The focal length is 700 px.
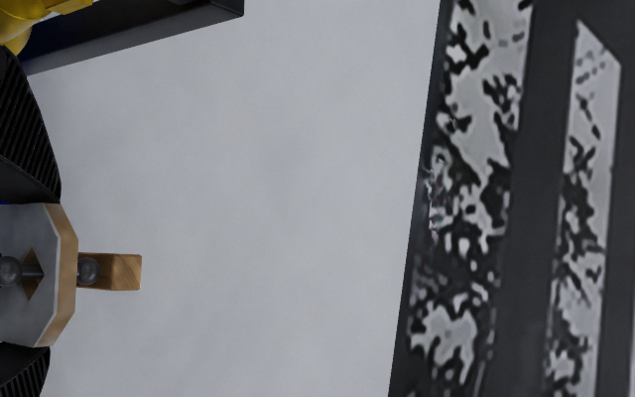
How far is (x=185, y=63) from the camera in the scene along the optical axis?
0.330m

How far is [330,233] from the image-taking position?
0.410 metres

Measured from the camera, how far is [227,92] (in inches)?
13.78

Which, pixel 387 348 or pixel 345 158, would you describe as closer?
pixel 345 158

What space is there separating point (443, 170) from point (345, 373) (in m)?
1.606

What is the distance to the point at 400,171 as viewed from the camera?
46.9 centimetres

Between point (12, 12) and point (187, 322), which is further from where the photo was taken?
point (187, 322)

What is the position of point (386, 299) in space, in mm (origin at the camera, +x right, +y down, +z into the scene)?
(45, 65, 452)

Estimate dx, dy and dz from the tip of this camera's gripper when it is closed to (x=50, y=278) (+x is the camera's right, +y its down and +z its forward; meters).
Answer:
(0.012, -0.001, -0.021)

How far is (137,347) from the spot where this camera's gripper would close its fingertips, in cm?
12.2

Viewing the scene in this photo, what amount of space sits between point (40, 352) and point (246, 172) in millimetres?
191

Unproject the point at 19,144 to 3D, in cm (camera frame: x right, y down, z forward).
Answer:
(-6.9, -1.3, 16.3)

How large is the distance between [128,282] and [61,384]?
0.111m

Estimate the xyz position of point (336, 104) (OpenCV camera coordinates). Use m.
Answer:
(0.012, -0.056, 0.418)

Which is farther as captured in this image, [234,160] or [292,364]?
[292,364]

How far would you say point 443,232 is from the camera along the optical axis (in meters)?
1.967

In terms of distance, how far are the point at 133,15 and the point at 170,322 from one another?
0.551 feet

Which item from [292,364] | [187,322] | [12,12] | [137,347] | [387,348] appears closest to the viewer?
[12,12]

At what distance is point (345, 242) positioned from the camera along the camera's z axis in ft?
1.381

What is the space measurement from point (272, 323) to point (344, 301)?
0.207 ft

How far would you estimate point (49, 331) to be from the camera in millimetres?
173

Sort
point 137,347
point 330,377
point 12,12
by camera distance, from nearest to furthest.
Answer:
point 12,12, point 137,347, point 330,377

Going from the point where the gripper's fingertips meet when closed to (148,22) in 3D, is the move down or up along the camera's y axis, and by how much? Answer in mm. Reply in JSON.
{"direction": "up", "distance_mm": 67}

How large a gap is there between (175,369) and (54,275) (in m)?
0.162

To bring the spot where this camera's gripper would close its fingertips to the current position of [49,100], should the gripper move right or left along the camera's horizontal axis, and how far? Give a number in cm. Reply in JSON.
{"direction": "left", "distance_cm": 2.9}

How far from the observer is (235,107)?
1.162 ft

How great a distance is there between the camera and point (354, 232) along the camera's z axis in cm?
42.8
